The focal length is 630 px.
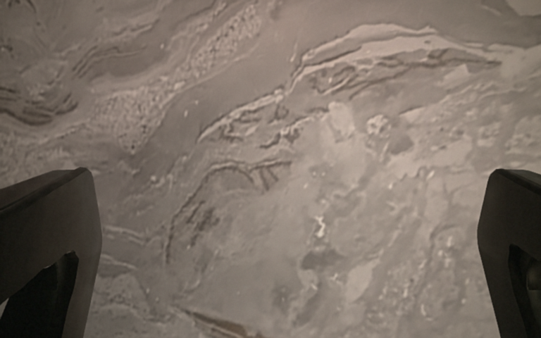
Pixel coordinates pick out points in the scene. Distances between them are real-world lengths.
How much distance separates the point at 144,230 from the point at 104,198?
25 mm

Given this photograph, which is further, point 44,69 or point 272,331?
point 44,69

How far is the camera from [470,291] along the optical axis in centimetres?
22.7

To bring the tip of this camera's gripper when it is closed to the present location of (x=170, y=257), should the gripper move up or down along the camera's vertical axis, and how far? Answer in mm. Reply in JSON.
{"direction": "down", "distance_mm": 30}

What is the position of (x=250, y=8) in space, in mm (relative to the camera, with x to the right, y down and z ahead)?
(-9, -75, 293)

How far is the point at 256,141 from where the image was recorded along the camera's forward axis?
268 mm

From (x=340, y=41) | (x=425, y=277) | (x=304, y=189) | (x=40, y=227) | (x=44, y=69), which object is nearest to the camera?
(x=40, y=227)

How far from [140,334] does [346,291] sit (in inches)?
3.31

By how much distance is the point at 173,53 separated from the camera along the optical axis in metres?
0.294

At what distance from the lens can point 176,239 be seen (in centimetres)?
26.0

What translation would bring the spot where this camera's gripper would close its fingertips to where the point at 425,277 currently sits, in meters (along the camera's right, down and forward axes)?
(0.054, 0.033, 0.137)

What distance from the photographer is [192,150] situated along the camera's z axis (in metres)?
0.273

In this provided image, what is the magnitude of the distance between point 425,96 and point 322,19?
6.0cm

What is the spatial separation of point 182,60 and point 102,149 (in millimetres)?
55

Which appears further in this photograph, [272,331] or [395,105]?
[395,105]

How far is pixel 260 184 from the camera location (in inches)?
10.25

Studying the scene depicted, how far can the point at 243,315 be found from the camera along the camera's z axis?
0.243 meters

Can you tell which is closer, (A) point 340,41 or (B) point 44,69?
(A) point 340,41

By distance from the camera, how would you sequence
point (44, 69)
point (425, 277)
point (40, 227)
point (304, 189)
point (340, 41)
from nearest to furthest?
point (40, 227)
point (425, 277)
point (304, 189)
point (340, 41)
point (44, 69)

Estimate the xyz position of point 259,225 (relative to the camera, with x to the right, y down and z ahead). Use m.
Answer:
(-0.004, 0.023, 0.254)

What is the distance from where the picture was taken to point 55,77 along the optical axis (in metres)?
0.305

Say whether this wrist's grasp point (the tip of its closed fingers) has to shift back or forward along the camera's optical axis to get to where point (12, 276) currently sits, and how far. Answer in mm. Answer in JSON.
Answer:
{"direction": "back", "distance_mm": 28}

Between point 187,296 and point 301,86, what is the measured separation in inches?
3.98

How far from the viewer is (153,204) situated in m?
0.268

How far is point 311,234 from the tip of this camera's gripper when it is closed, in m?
0.155

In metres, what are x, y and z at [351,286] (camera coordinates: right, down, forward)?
(0.031, 0.045, 0.237)

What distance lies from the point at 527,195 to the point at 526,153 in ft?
0.566
